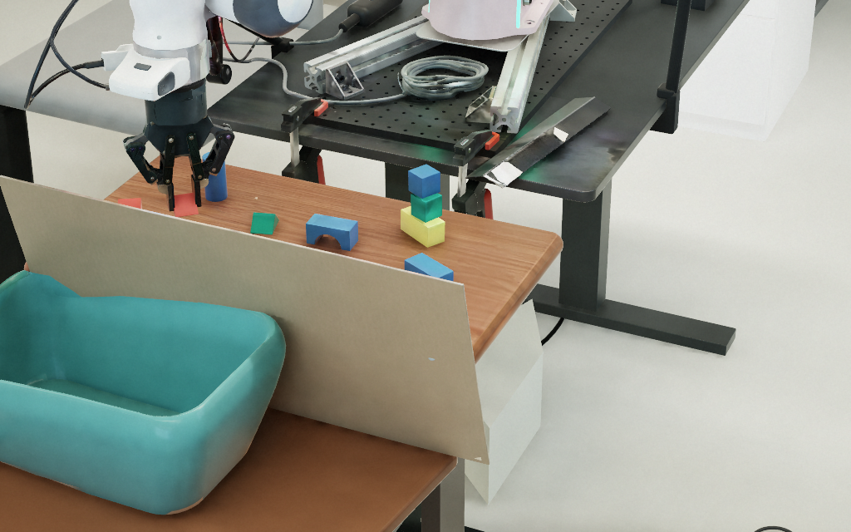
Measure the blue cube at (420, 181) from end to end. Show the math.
True size ~ 4.1 cm
Endpoints: (408, 181), (440, 181)
Size in the image = 440 - 408 = 32 px
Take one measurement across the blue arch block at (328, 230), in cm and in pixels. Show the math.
True size ~ 6.7 cm
Endpoints: (305, 227), (358, 236)
Size in the image = sqrt((358 - 305)**2 + (236 - 227)**2) = 54 px
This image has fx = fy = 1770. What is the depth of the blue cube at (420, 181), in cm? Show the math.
Depth = focal length * true size / size in the image = 1770 * 4.1 / 32 = 226.8 cm
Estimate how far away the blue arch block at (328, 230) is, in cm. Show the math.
Depth = focal length * true size / size in the image = 1770 * 6.7 / 54 = 219.6 cm
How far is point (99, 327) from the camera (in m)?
2.190
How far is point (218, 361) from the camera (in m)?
2.109
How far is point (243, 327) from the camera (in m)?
2.070
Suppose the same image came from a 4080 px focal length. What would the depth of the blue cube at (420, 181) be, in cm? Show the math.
Depth = focal length * true size / size in the image = 4080 * 4.1 / 32 = 522.8 cm
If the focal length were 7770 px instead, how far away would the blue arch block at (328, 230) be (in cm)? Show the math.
Depth = focal length * true size / size in the image = 7770 * 6.7 / 54 = 964.1 cm
